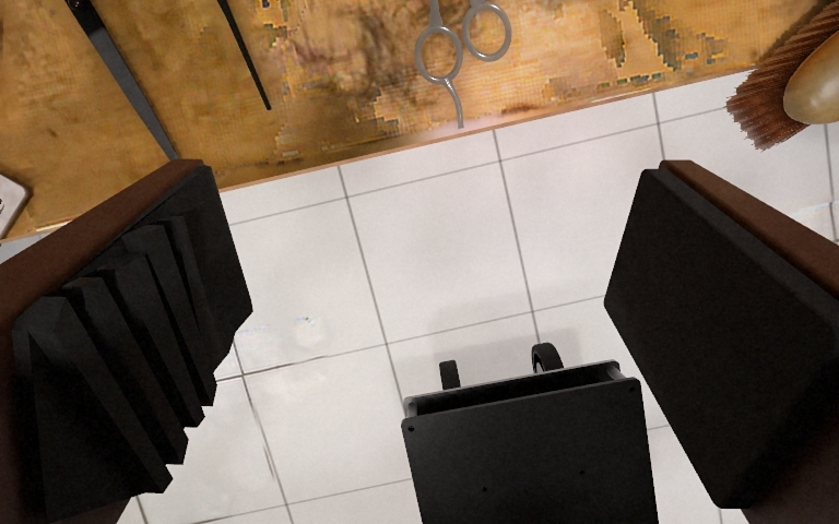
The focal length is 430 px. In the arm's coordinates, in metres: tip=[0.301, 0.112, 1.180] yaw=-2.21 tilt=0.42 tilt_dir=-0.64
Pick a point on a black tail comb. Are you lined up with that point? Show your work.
Black tail comb: pixel (251, 68)
Where the gripper would land: (422, 198)
Gap right in the picture ≈ -0.081 m
Gap up in the picture ≈ 0.066 m
Picture right, in the arm's axes = (cos(yaw), sin(yaw)) = (cos(-2.21), sin(-2.21)) = (-0.597, -0.803)
Picture up, in the arm's axes = (-sin(yaw), cos(yaw)) = (0.803, -0.597)
Move = gap right * picture right + gap up * picture up = -0.081 * (-0.597, -0.803) + 0.066 * (0.803, -0.597) = (0.101, 0.026) m
Target = tip + move = (0.301, 0.112) + (0.101, 0.026) = (0.402, 0.138) m
Length of the move = sqrt(0.101^2 + 0.026^2) = 0.104 m
Lined up (within 0.02 m)? 0.104 >= 0.02, so no
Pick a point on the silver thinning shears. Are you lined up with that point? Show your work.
Silver thinning shears: pixel (434, 21)
Where the gripper would land: (422, 198)
Gap right in the picture ≈ 0.004 m
Gap up in the picture ≈ 0.085 m
Picture right, in the arm's axes = (cos(yaw), sin(yaw)) = (cos(-2.21), sin(-2.21)) = (-0.597, -0.803)
Picture up, in the arm's axes = (-sin(yaw), cos(yaw)) = (0.803, -0.597)
Move = gap right * picture right + gap up * picture up = 0.004 * (-0.597, -0.803) + 0.085 * (0.803, -0.597) = (0.066, -0.054) m
Target = tip + move = (0.301, 0.112) + (0.066, -0.054) = (0.367, 0.058) m
Length of the move = sqrt(0.066^2 + (-0.054)^2) = 0.085 m
Lined up (within 0.02 m)? 0.085 >= 0.02, so no
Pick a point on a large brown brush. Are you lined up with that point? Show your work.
Large brown brush: pixel (804, 69)
Where the gripper would land: (422, 198)
Gap right in the picture ≈ 0.152 m
Gap up in the picture ≈ 0.058 m
Picture right, in the arm's axes = (cos(yaw), sin(yaw)) = (cos(-2.21), sin(-2.21)) = (-0.597, -0.803)
Picture up, in the arm's axes = (-sin(yaw), cos(yaw)) = (0.803, -0.597)
Move = gap right * picture right + gap up * picture up = 0.152 * (-0.597, -0.803) + 0.058 * (0.803, -0.597) = (-0.044, -0.157) m
Target = tip + move = (0.301, 0.112) + (-0.044, -0.157) = (0.257, -0.045) m
Length of the move = sqrt((-0.044)^2 + (-0.157)^2) = 0.163 m
Lined up (within 0.02 m)? 0.163 >= 0.02, so no
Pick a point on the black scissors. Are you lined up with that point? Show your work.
Black scissors: pixel (148, 115)
Where the gripper would land: (422, 198)
Gap right in the picture ≈ -0.131 m
Gap up in the picture ≈ 0.044 m
Picture right, in the arm's axes = (cos(yaw), sin(yaw)) = (cos(-2.21), sin(-2.21)) = (-0.597, -0.803)
Picture up, in the arm's axes = (-sin(yaw), cos(yaw)) = (0.803, -0.597)
Move = gap right * picture right + gap up * picture up = -0.131 * (-0.597, -0.803) + 0.044 * (0.803, -0.597) = (0.114, 0.079) m
Target = tip + move = (0.301, 0.112) + (0.114, 0.079) = (0.415, 0.191) m
Length of the move = sqrt(0.114^2 + 0.079^2) = 0.139 m
Lined up (within 0.02 m)? 0.139 >= 0.02, so no
